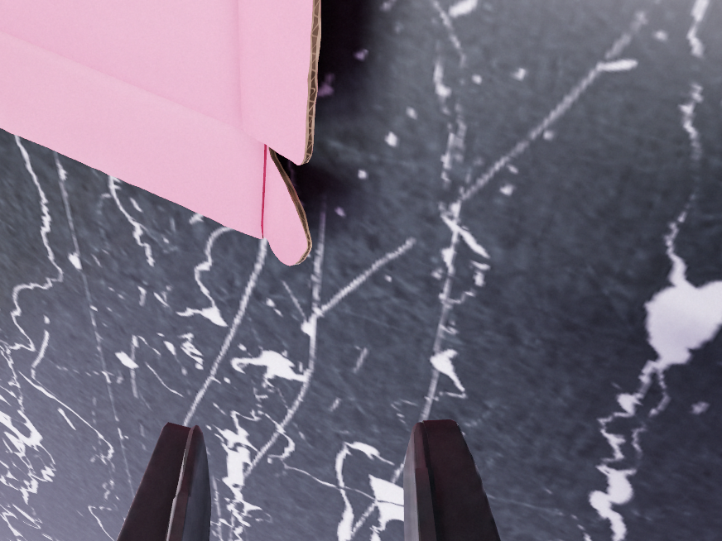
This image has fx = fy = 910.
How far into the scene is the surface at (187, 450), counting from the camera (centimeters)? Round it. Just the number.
10
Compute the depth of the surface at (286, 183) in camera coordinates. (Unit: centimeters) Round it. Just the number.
15
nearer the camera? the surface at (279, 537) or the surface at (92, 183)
surface at (92, 183)
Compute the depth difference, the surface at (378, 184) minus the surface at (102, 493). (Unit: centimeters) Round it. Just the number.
-18
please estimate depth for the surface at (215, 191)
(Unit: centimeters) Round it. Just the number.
17
